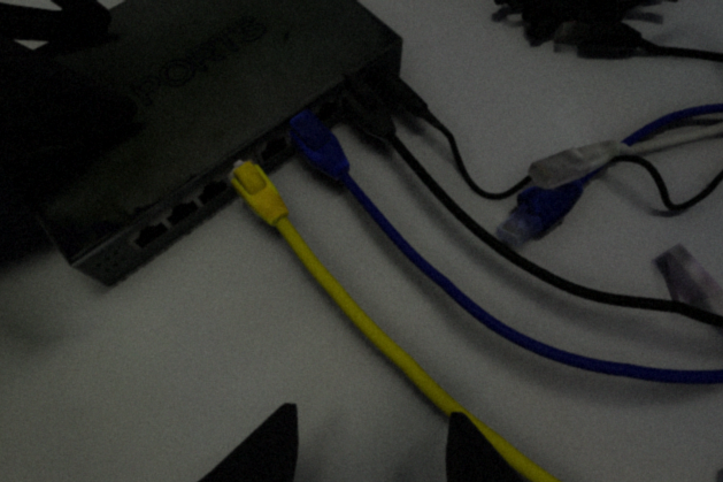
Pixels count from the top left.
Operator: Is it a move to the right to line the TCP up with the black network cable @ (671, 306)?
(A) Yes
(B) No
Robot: (A)
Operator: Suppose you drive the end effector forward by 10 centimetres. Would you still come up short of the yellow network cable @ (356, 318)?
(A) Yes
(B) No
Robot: (B)
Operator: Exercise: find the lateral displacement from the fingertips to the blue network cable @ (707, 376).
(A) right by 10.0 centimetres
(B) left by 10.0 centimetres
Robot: (A)
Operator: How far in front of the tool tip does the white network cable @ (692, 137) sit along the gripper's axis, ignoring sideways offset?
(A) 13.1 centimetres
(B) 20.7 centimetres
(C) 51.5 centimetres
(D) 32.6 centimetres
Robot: (A)
